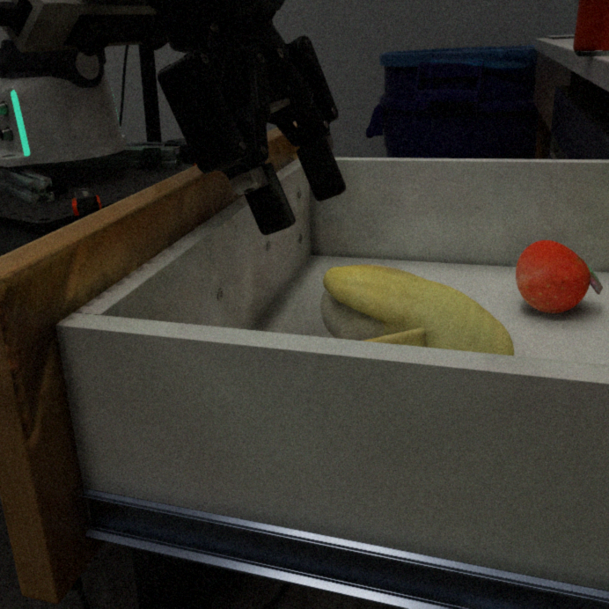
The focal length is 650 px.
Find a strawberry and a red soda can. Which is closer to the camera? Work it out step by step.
Strawberry: at (554, 265), depth: about 44.9 cm
Red soda can: at (598, 10), depth: about 74.2 cm
Depths: 44.9 < 74.2
Closer to the camera: strawberry
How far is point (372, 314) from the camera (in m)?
0.382
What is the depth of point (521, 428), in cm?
21.7
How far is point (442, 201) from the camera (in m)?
0.572
